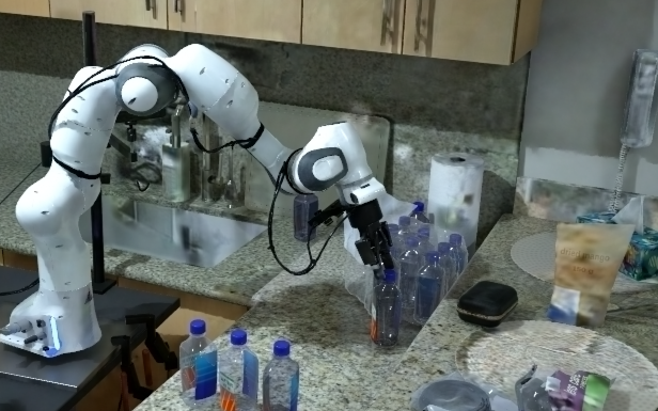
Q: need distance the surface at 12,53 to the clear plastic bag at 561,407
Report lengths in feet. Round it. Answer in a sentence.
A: My estimate is 8 ft.
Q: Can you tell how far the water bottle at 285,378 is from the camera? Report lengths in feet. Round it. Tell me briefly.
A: Roughly 5 ft.
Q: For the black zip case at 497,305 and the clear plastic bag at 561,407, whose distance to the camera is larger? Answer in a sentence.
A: The black zip case is further away.
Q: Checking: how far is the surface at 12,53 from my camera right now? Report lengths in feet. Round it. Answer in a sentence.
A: Its depth is about 10 ft.
